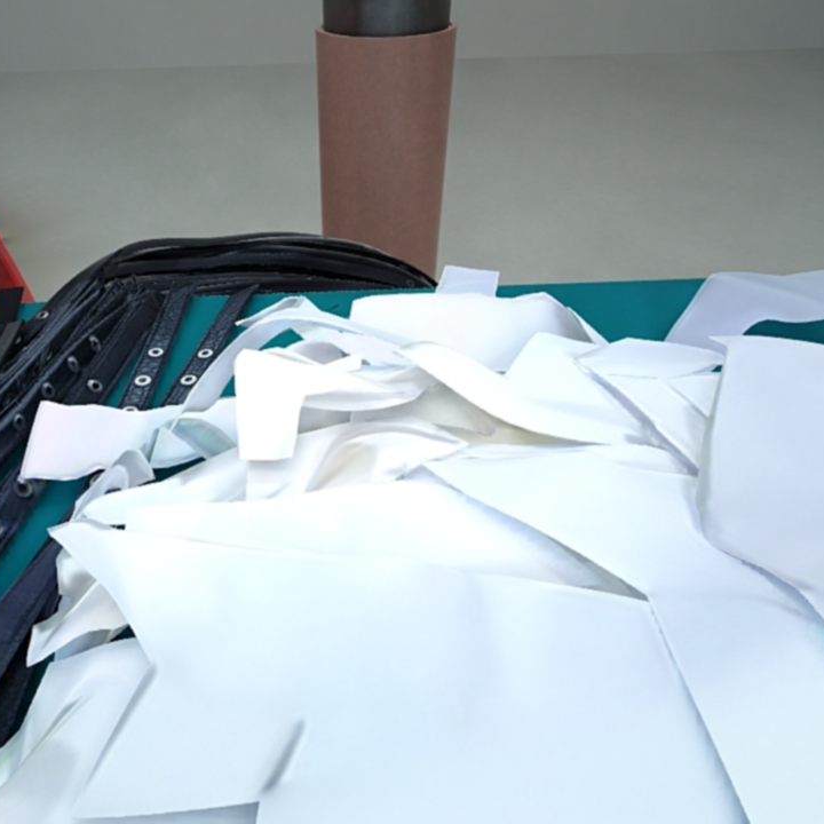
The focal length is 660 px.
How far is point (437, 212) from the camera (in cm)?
92.7
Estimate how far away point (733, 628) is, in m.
0.154
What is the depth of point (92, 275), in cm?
50.5
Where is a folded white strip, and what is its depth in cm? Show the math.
Pixel: (275, 418)
Edge pixels: (235, 406), (419, 394)
Span in the image = √((419 - 235)² + (406 - 394)²) = 184 px
Physical span ≈ 6.9 cm
Distance from the camera = focal length · physical span / span in the image = 660 · 6.9 / 184 = 24.8 cm
